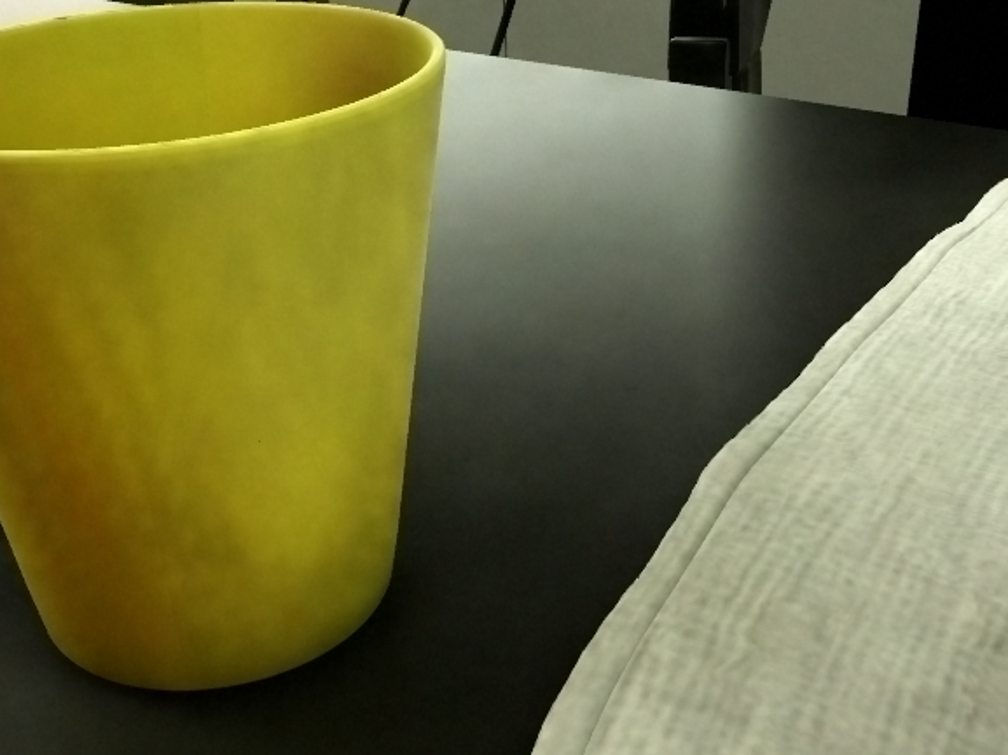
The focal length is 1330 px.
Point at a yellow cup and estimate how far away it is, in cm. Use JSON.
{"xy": [220, 441], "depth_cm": 16.3}
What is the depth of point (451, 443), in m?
0.249
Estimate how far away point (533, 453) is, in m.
0.244
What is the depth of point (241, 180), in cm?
14.5
